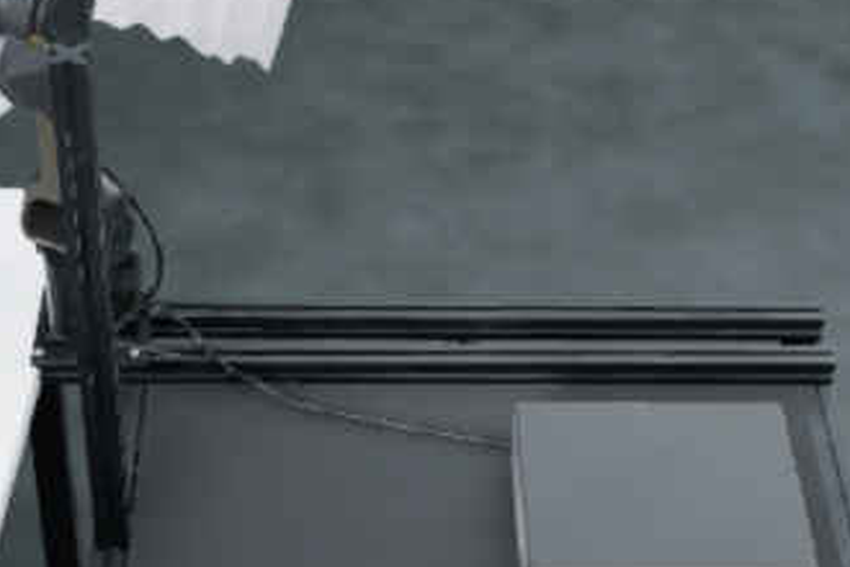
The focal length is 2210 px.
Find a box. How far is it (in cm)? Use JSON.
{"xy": [719, 539], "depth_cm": 199.6}
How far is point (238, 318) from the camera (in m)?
2.271
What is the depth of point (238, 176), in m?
3.761
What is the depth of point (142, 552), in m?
2.037
